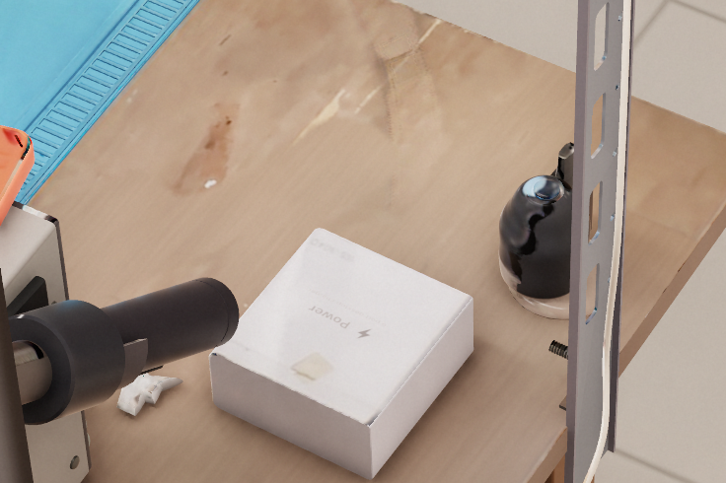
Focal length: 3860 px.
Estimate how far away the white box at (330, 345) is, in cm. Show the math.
Actual size ≈ 9.1 cm
Endpoints: (249, 306), (437, 396)
Size in pixels = √((437 - 249)² + (396 - 306)²) = 208 px
Distance from the camera = focal length · actual size / size in pixels = 3860 · 9.1 / 208 = 168.9 cm
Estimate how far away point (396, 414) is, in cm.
166.4
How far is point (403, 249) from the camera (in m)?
1.759
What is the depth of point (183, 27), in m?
1.849
